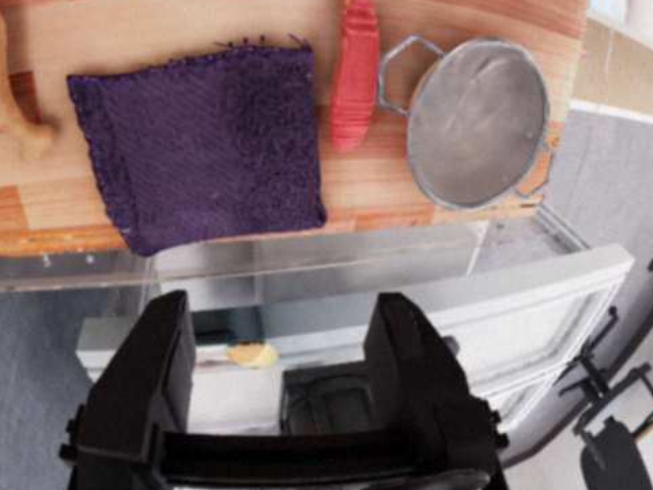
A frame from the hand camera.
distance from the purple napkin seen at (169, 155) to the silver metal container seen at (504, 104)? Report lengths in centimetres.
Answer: 18.9 centimetres
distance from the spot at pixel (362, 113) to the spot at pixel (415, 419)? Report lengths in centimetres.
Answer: 14.2 centimetres
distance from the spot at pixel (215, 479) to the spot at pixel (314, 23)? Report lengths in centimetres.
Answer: 17.6 centimetres
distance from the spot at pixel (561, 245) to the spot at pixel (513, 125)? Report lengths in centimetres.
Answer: 42.4 centimetres
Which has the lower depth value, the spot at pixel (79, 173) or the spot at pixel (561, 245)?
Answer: the spot at pixel (79, 173)
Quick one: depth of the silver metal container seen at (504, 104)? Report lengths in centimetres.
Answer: 20.3 centimetres
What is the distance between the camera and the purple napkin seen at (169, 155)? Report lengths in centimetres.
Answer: 16.5 centimetres
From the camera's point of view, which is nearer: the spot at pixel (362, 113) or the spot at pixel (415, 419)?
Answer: the spot at pixel (415, 419)
